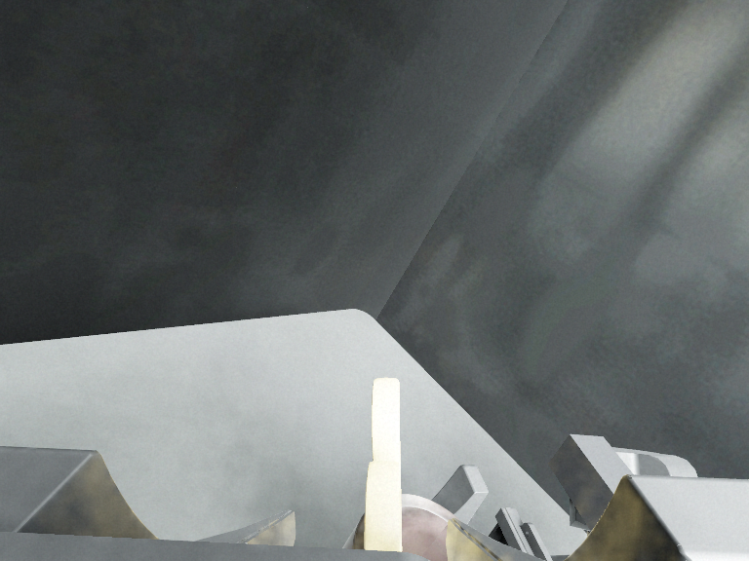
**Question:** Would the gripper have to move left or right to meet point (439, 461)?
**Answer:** Looks like right.

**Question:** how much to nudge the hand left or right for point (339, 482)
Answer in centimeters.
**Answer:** 3.3 centimetres to the left to line up with point (339, 482).

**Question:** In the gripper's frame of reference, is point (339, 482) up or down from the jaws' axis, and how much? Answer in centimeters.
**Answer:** The up/down offset of point (339, 482) from the tool axis, in gripper coordinates, is 15.0 centimetres down.

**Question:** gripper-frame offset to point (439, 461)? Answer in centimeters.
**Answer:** In the end effector's own frame, reaching point (439, 461) takes a move of 5.7 centimetres to the right, 19.3 centimetres down and 23.2 centimetres forward.

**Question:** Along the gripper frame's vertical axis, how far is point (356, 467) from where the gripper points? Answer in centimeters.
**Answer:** For the arm to point straight at point (356, 467), its up/down shift in the tool frame is 15.5 centimetres down.

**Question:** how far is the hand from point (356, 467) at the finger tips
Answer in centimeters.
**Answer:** Looks like 24.0 centimetres.

